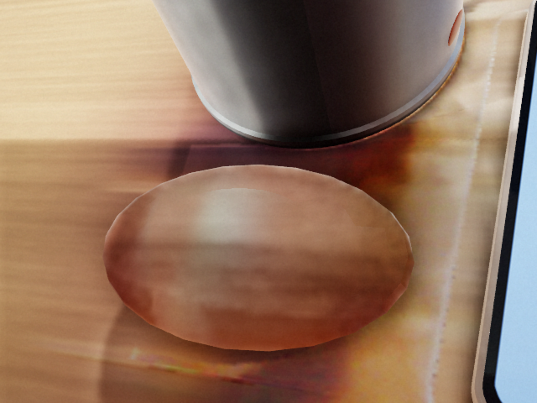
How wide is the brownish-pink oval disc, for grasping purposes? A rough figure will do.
0.07 metres wide.
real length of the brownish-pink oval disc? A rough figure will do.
I'd guess 0.11 metres.
